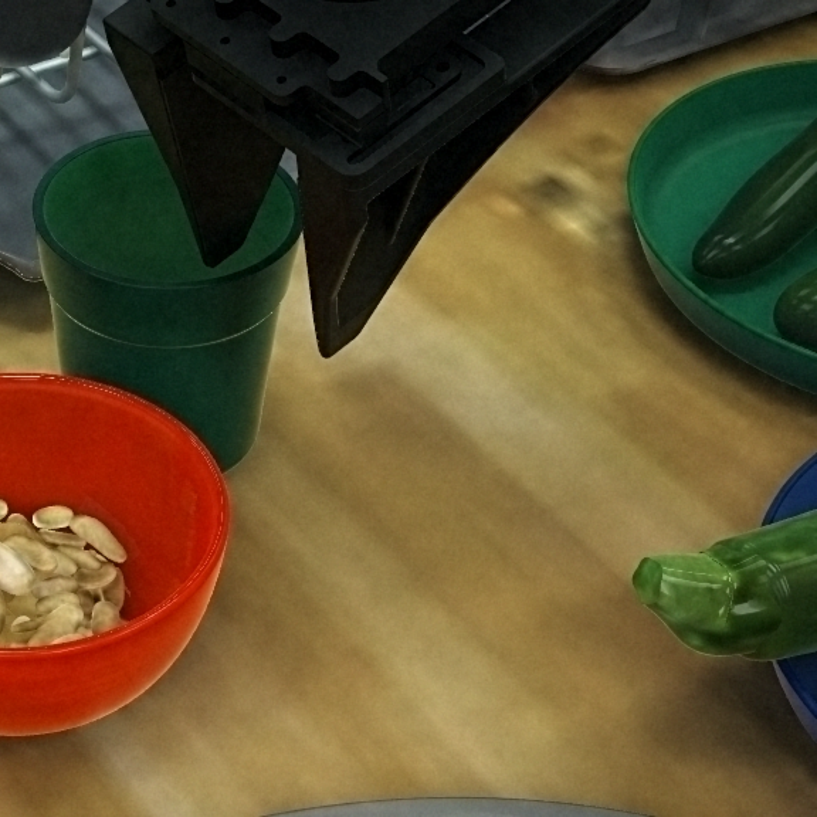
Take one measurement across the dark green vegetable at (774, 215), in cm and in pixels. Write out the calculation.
Actual size ≈ 2.7 cm
Edge pixels: (744, 182), (798, 242)
Size in the image = √((798 − 744)² + (242 − 182)²) = 81 px
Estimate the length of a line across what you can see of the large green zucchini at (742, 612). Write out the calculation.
Actual size ≈ 3.2 cm
Edge pixels: (722, 539), (756, 660)
Size in the image = √((756 − 722)² + (660 − 539)²) = 126 px
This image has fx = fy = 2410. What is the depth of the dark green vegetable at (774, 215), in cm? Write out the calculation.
Depth = focal length × actual size / size in the image = 2410 × 2.7 / 81 = 80.3 cm
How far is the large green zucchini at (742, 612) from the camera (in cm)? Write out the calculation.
Depth = focal length × actual size / size in the image = 2410 × 3.2 / 126 = 61.2 cm
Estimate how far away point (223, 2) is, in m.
0.57
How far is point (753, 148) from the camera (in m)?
0.84
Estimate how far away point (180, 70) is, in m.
0.60
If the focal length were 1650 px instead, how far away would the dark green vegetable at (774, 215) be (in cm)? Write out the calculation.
Depth = focal length × actual size / size in the image = 1650 × 2.7 / 81 = 55.0 cm
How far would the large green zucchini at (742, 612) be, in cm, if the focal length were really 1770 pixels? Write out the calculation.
Depth = focal length × actual size / size in the image = 1770 × 3.2 / 126 = 45.0 cm
